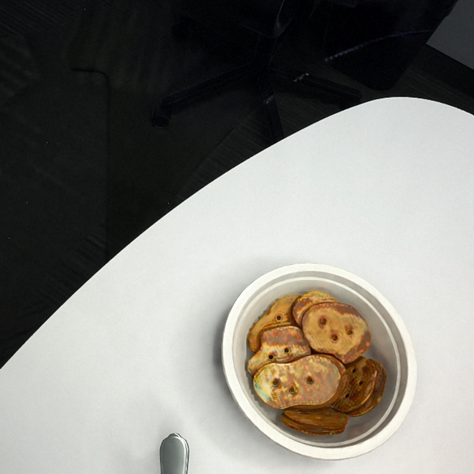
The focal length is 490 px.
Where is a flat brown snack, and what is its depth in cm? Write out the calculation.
Pixel: (276, 338)
Opposite edges: (250, 358), (303, 335)
Apparent size = √((303 − 250)² + (358 − 335)²) = 58 px
True size ≈ 4.9 cm
Depth = focal length × true size ÷ apparent size = 490 × 4.9 ÷ 58 = 41.4 cm
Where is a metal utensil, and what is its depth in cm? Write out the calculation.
Pixel: (178, 451)
Opposite edges: (159, 453), (189, 453)
Apparent size = 189 − 159 = 30 px
True size ≈ 2.0 cm
Depth = focal length × true size ÷ apparent size = 490 × 2.0 ÷ 30 = 32.7 cm
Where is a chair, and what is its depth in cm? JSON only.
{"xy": [274, 24], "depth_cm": 120.6}
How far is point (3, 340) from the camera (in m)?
1.145
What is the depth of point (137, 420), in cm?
39.5
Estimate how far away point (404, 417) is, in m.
0.368
